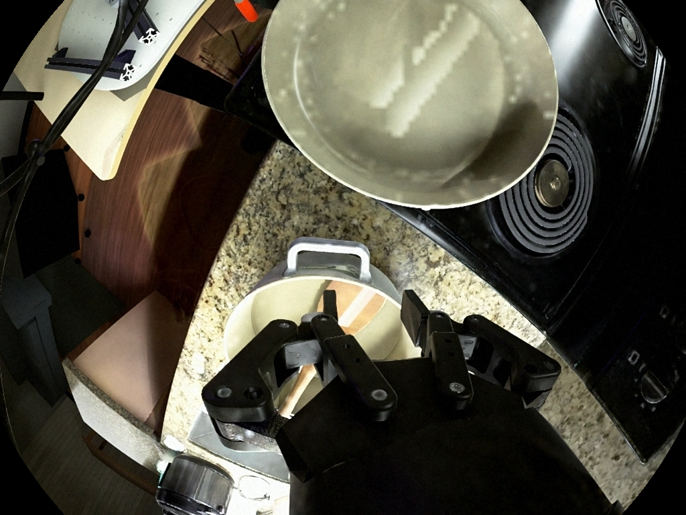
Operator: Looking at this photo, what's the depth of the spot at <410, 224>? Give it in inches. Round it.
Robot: 11
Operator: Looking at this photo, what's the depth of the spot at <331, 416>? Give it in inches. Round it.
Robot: 3
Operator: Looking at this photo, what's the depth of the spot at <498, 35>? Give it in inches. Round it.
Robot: 7
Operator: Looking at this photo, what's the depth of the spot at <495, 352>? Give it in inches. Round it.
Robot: 4
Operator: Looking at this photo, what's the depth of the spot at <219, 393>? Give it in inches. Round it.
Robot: 3
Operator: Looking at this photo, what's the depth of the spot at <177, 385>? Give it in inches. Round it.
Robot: 19
